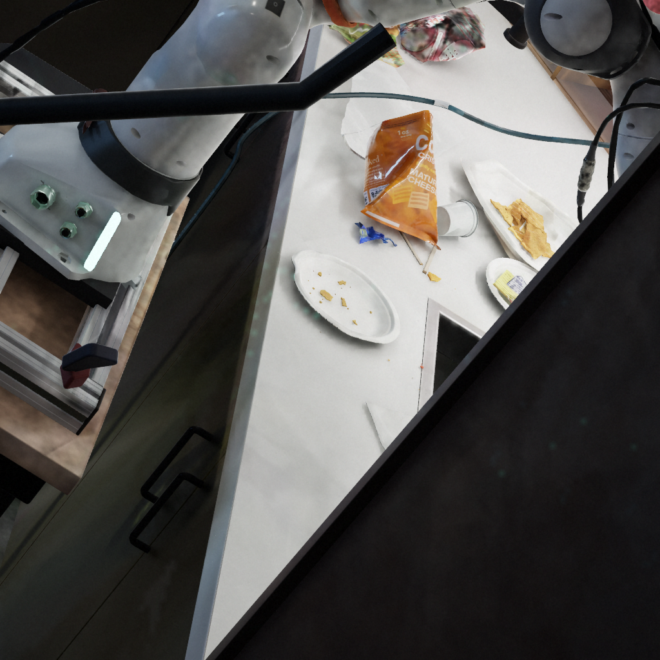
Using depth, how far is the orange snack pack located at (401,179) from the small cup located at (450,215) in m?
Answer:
0.11
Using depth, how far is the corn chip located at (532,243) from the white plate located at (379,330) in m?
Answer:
0.47
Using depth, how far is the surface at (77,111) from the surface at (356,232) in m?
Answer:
0.98
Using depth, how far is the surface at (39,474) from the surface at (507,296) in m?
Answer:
0.86
